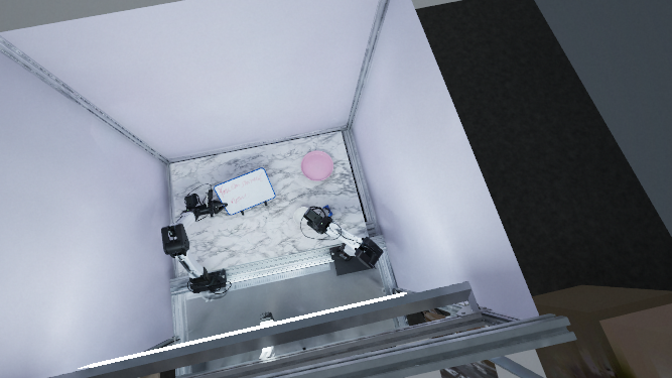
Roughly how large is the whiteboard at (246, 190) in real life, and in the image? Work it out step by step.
Actual span ~ 29.8 cm
Edges: (220, 201), (269, 181)
Span in pixels = sqrt((269 - 220)**2 + (201 - 181)**2) = 53 px
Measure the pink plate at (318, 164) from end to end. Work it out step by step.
Actual span ~ 19.8 cm
Edges: (301, 165), (333, 165)
Span in pixels = 333 - 301 = 32 px
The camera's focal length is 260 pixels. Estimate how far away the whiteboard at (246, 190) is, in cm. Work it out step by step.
Distance = focal length * actual span / span in pixels = 260 * 29.8 / 53 = 146.2 cm
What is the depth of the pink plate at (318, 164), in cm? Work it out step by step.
Distance = focal length * actual span / span in pixels = 260 * 19.8 / 32 = 160.9 cm
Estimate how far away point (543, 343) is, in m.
0.481
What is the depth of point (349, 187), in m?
1.602
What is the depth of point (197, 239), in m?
1.541
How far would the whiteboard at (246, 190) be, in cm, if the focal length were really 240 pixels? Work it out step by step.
Distance = focal length * actual span / span in pixels = 240 * 29.8 / 53 = 134.9 cm
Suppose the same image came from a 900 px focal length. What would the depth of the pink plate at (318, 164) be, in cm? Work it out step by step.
Distance = focal length * actual span / span in pixels = 900 * 19.8 / 32 = 556.9 cm
